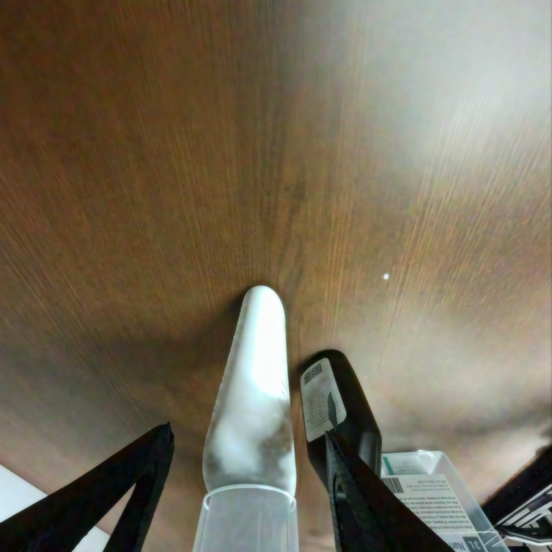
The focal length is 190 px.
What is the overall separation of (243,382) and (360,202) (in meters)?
0.11

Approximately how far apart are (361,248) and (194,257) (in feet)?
0.37

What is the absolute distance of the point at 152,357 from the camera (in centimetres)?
17.4

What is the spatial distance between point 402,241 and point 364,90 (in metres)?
0.09

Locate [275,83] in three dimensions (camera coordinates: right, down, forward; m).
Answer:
(0.000, -0.092, 0.092)

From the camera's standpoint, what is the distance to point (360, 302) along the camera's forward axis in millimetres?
148

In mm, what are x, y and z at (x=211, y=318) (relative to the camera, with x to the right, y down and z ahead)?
(-52, 34, 155)

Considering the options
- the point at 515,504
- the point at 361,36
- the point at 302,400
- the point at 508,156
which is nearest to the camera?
the point at 361,36

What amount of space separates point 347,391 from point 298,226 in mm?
116

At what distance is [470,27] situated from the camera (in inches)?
3.31

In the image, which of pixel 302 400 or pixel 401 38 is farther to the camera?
pixel 302 400

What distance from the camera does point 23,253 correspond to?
0.13 meters

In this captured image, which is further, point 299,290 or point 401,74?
point 299,290

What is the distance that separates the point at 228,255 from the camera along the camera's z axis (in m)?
0.13

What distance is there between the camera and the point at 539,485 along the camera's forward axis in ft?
0.87

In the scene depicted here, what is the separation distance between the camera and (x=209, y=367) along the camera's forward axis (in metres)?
0.18

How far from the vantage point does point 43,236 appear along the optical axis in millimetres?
125
